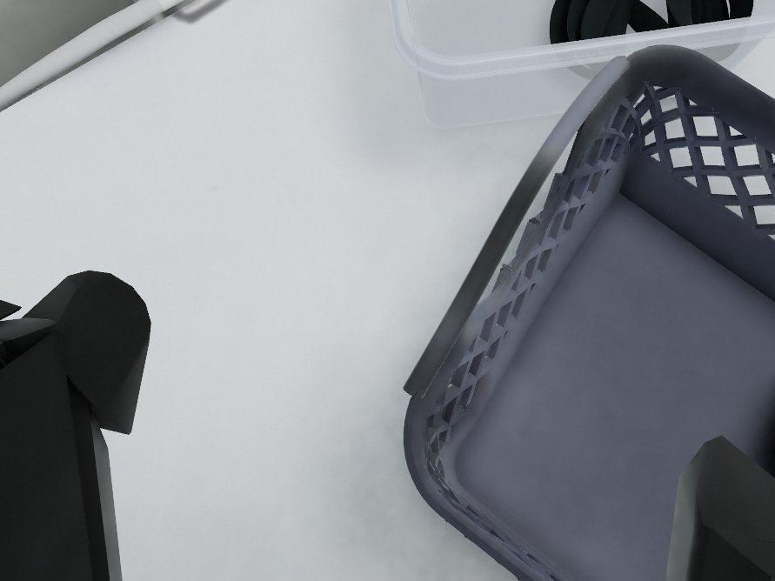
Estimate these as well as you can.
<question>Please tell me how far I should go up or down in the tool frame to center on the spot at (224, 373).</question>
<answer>3.7 cm down</answer>
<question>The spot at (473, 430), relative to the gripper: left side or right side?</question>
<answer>right</answer>
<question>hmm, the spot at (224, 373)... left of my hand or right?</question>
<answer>left</answer>
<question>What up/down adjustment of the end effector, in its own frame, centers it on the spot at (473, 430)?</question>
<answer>5.1 cm down</answer>
